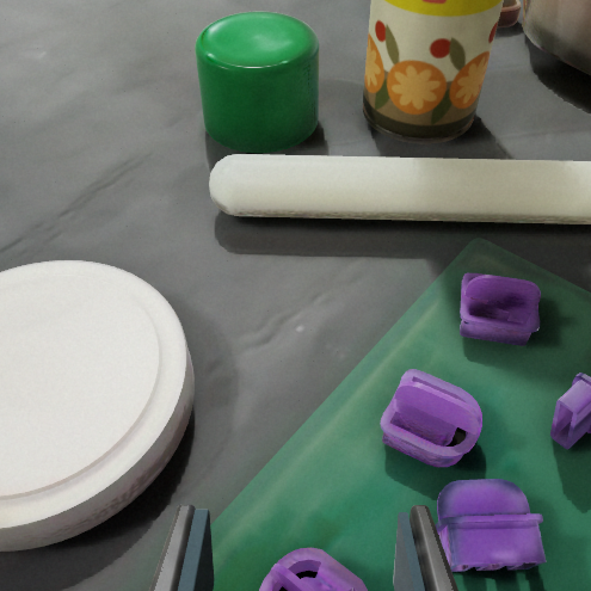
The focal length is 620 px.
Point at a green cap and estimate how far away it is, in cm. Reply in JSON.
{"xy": [253, 77], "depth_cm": 27.2}
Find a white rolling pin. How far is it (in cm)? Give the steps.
Location: (290, 177)
Edge pixels: (444, 220), (445, 158)
Span in the image = sqrt((445 - 444)**2 + (220 - 158)**2) = 62 px
True span ~ 2.5 cm
Depth = focal length * true span / span in the image = 620 * 2.5 / 62 = 25.0 cm
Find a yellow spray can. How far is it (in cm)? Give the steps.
Location: (411, 22)
Edge pixels: (370, 16), (496, 27)
Span in the image = sqrt((496 - 370)**2 + (27 - 16)**2) = 126 px
True span ~ 5.5 cm
Depth = focal length * true span / span in the image = 620 * 5.5 / 126 = 27.1 cm
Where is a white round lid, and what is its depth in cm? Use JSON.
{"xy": [30, 400], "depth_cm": 19.4}
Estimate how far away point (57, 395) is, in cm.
19.5
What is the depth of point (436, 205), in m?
0.254
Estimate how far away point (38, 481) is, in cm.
17.7
